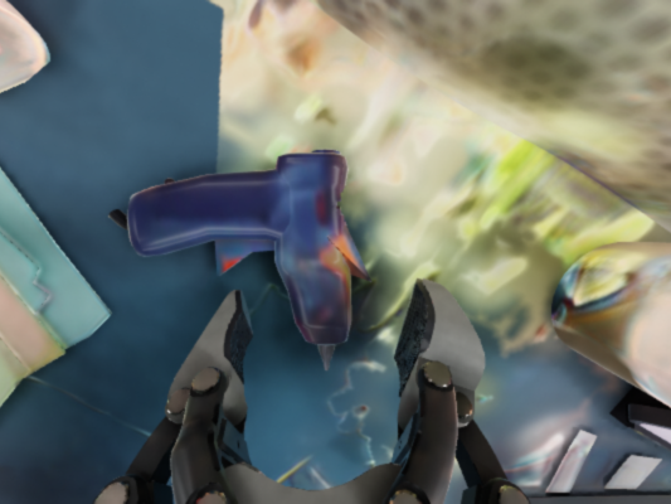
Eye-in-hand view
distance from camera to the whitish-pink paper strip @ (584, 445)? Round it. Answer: 16 cm
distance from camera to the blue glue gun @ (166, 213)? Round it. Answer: 12 cm
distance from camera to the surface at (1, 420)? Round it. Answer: 17 cm
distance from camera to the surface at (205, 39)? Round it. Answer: 12 cm
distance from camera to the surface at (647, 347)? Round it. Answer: 10 cm
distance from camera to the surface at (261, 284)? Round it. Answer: 15 cm
